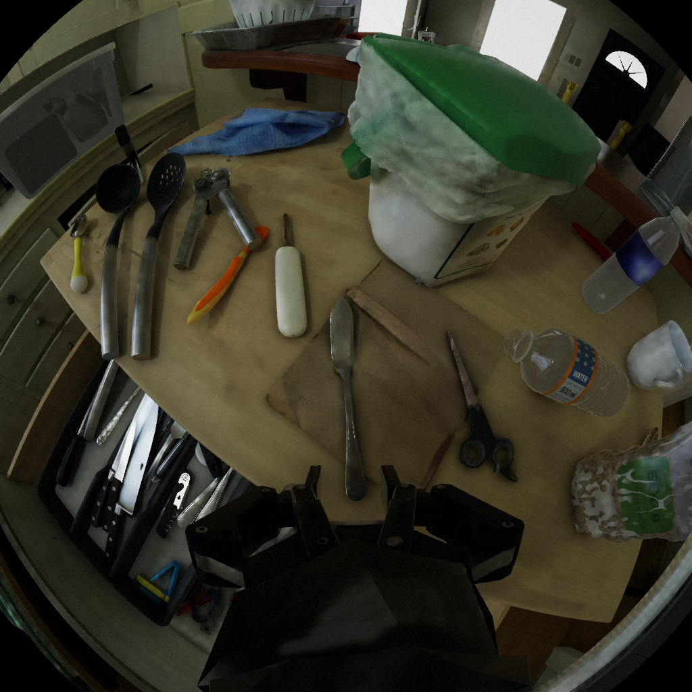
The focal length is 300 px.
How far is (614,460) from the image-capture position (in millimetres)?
190

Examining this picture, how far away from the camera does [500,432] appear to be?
267 mm

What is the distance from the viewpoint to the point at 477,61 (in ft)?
0.492

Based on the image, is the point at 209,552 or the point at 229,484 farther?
the point at 229,484

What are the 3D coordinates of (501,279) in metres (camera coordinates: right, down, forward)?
(0.205, -0.087, 0.351)

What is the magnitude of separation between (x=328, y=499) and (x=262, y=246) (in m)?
0.287

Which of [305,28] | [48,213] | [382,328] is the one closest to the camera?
[382,328]

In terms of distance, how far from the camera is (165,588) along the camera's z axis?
299 millimetres

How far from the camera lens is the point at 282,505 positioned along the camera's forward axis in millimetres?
134

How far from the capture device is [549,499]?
237 mm

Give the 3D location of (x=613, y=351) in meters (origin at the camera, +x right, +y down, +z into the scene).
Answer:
(0.402, 0.009, 0.324)

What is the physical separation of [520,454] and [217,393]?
30.7 centimetres

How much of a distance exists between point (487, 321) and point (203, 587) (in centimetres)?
55.5

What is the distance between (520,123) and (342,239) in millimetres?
253

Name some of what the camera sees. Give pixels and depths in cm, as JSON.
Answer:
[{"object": "water bottle", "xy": [660, 233], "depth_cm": 20.1}, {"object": "yellow handled utensil", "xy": [80, 287], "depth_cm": 28.2}, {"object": "translucent box", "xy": [104, 107], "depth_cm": 42.4}, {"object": "white handled peeler", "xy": [286, 294], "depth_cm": 29.2}, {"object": "green topped container", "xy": [449, 106], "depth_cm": 13.1}, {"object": "slotted kitchen utensil", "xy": [145, 269], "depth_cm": 28.3}]

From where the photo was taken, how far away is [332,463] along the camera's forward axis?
0.245 m

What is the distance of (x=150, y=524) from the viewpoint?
1.103 feet

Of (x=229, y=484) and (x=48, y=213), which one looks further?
(x=48, y=213)
